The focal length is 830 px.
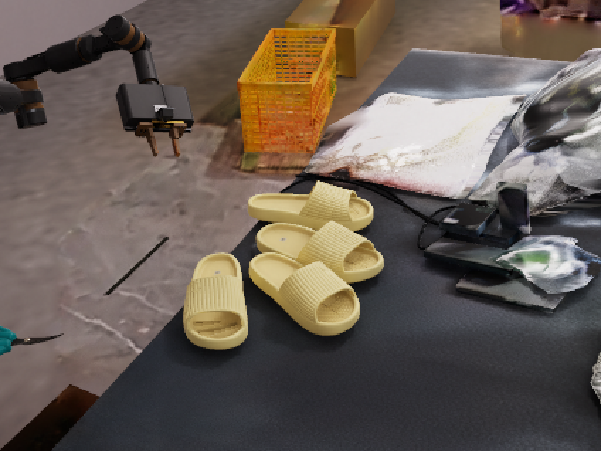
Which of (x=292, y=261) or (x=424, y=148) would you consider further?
(x=424, y=148)

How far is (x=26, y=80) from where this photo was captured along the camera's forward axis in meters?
1.863

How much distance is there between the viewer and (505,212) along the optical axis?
4.958ft

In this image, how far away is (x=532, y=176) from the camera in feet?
5.278

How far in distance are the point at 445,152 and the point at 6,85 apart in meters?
0.941

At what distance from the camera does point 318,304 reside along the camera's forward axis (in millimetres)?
1323

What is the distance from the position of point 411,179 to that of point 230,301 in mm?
582

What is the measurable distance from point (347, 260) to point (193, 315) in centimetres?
31.3

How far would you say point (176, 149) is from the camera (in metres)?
1.647

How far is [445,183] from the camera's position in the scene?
172.7 centimetres

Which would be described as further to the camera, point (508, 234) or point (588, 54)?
point (588, 54)

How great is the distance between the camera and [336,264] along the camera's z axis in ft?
4.708

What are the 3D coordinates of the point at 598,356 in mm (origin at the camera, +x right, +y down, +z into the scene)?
(444, 195, 1249)

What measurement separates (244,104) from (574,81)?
190.3cm

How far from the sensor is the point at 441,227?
1.562 metres

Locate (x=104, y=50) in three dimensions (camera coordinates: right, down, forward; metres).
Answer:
(-0.416, -0.371, 1.754)

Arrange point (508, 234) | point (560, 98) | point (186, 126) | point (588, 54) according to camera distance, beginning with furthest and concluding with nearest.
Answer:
point (588, 54) → point (560, 98) → point (186, 126) → point (508, 234)
